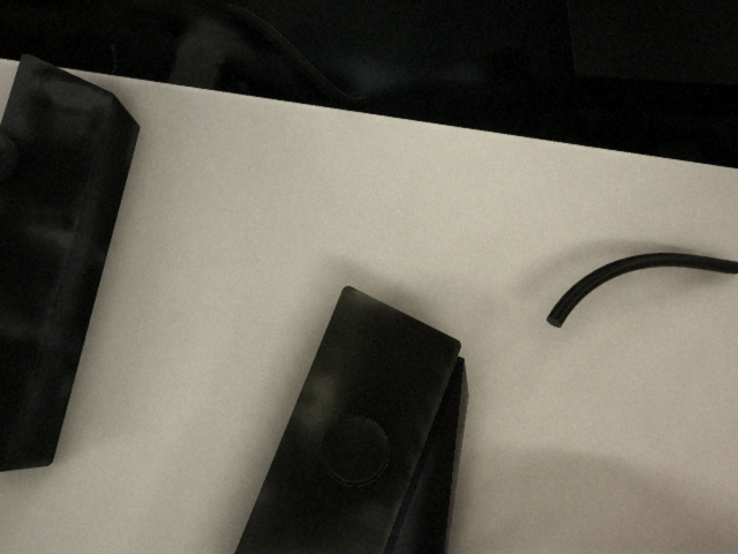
Question: Has the point at (45,435) got more than 7.4 centimetres of space between it and the camera?
Answer: yes

Question: I'd like to know which is nearer the camera: the point at (205,431) or the point at (469,179).
Answer: the point at (205,431)

Question: Let me know the depth of the point at (697,362).
Answer: 19.1 centimetres

Question: Give the depth of the point at (93,530) relative to the camera.
Answer: 16.7 centimetres

Question: how far away is the point at (708,203) from the camera in this shot
Answer: 21.2 centimetres

